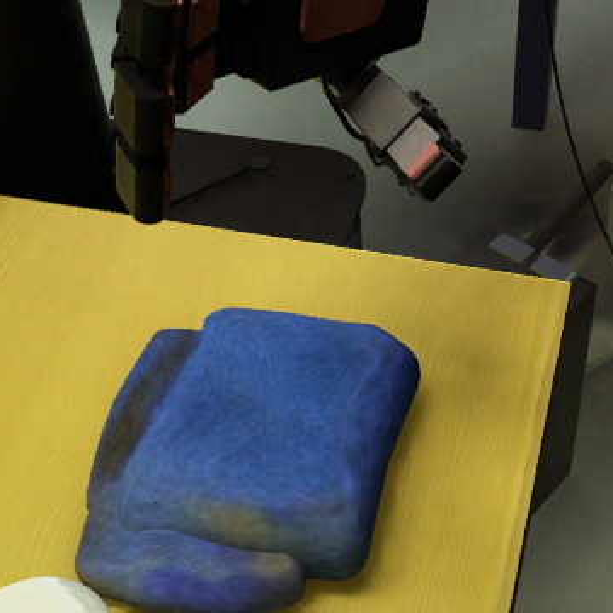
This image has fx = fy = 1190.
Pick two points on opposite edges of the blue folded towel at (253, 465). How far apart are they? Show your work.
Real span: about 18.8 cm
Edges: (105, 421), (379, 503)
Apparent span = sqrt((379 - 105)^2 + (503 - 421)^2) = 286 px
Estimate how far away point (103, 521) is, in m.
0.729
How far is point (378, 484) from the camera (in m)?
0.732
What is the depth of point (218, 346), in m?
0.779
